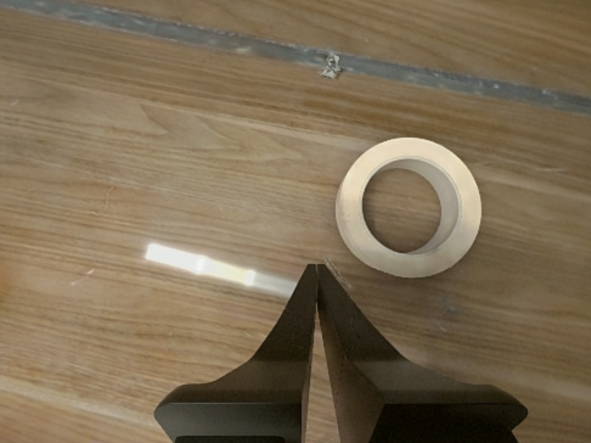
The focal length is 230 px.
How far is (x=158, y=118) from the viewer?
9.00 inches

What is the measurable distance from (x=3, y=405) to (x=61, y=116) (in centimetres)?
26.6

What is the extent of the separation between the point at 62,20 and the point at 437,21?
1.220 feet

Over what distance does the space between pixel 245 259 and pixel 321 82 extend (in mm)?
185

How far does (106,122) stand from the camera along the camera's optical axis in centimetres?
23.0

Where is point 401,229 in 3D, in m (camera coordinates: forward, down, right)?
(0.212, 0.007, 0.098)

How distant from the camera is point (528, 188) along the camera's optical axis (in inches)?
8.38

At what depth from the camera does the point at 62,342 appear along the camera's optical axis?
21.1 centimetres

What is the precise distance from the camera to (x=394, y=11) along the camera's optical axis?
0.233 metres

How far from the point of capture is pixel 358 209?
0.191m

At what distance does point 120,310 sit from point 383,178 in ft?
0.883

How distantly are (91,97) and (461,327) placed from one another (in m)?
0.407

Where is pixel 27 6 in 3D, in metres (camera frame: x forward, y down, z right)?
(0.243, -0.215, -0.268)

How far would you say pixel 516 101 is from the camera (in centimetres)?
22.1

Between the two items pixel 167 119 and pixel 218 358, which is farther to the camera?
pixel 167 119

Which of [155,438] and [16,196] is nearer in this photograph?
[155,438]

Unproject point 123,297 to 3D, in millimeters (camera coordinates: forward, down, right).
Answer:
(213, 69, -156)

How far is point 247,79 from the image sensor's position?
0.755 ft

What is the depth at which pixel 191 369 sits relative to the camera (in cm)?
20.5

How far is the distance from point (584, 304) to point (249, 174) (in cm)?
32.5

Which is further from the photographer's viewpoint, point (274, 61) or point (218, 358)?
point (274, 61)
